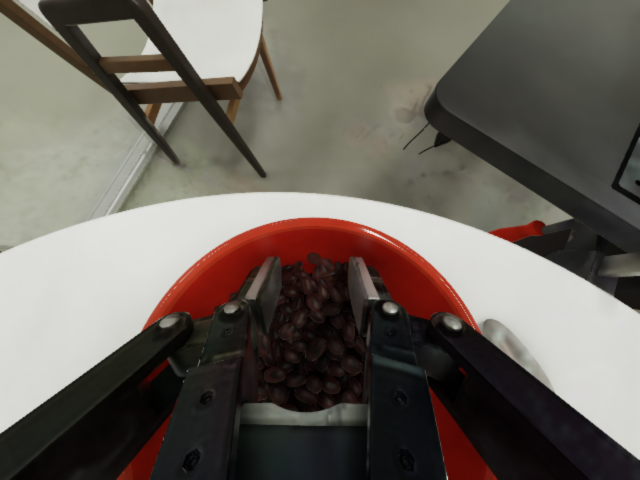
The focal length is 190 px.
* **camera range to the white furniture at (213, 56):** 630 millimeters
* **depth to the spot at (580, 212):** 155 millimeters
* **the spot at (374, 263) z-depth:** 113 millimeters
* **the spot at (50, 21) distance from viewpoint:** 414 millimeters
